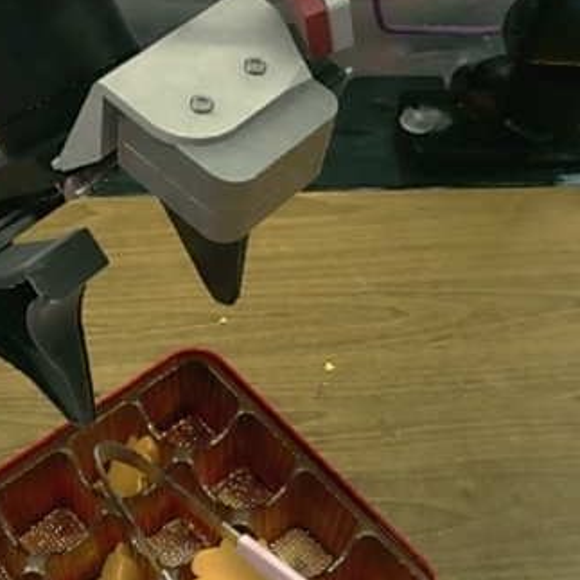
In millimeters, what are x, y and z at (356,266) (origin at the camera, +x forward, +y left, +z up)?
(655, -43, 16)

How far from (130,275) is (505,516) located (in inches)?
10.52

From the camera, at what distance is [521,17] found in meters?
0.633

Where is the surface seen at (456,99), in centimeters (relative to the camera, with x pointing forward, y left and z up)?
(73.4, -12.5, 14.3)

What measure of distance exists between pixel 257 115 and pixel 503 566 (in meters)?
0.373

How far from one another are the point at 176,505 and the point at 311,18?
346mm

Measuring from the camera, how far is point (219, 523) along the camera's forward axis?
1.508 feet

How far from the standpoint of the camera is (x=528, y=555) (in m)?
0.539

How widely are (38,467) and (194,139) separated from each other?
1.028 feet

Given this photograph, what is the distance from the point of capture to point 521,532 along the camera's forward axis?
54.7 centimetres

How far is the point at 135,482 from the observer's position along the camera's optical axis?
50.3cm

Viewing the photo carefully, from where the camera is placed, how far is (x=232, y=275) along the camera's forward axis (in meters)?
0.387

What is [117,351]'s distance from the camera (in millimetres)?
598

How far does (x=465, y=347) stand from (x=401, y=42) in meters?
0.310

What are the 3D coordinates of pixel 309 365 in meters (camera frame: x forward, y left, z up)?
(0.603, -0.011, -0.045)

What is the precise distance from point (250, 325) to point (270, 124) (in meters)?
0.392

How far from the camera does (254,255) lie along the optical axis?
0.654 meters

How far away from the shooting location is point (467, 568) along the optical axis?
53.2cm
